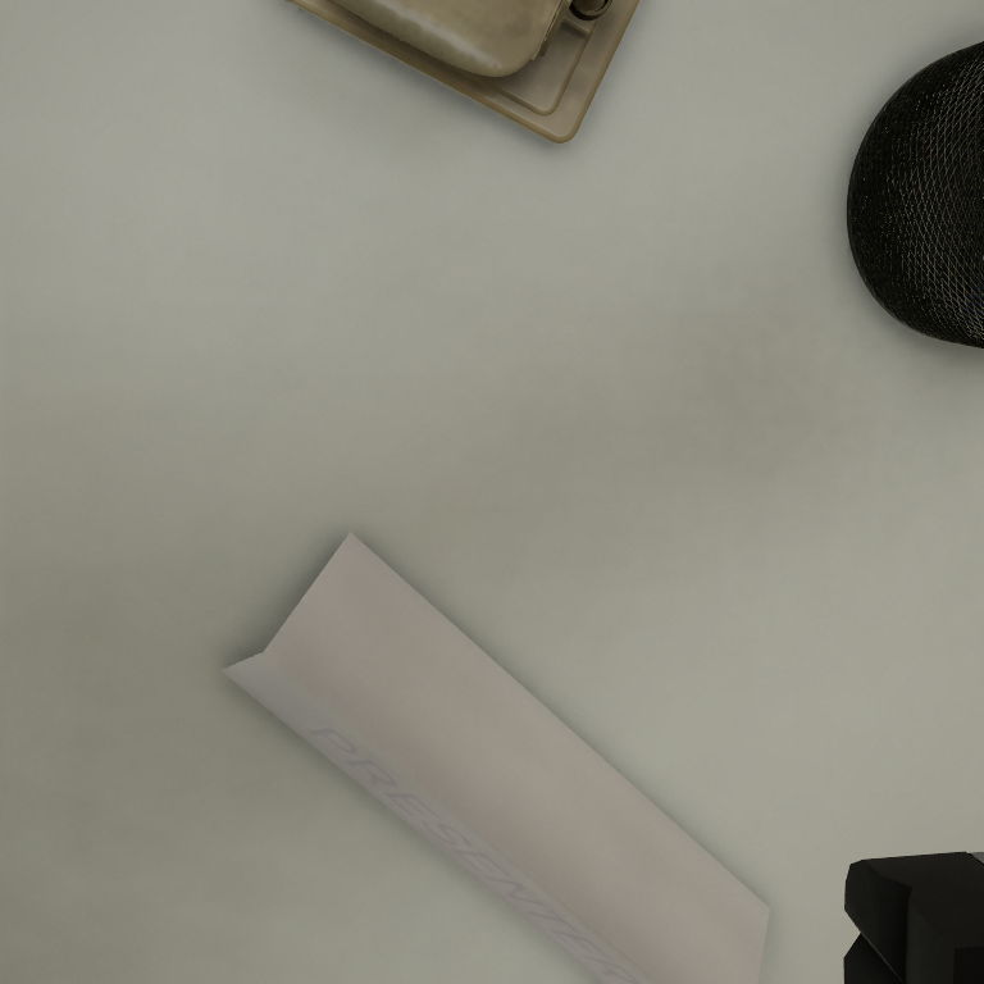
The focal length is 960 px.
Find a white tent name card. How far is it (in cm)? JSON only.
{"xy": [478, 747], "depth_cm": 28.8}
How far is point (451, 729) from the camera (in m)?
0.28
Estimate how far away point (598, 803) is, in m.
0.31
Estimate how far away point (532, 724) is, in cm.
30.6
